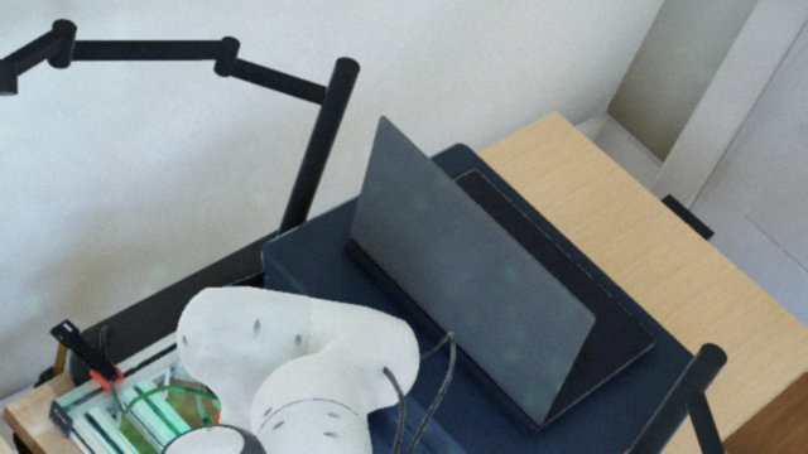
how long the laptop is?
0.41m

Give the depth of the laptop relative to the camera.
1.84m

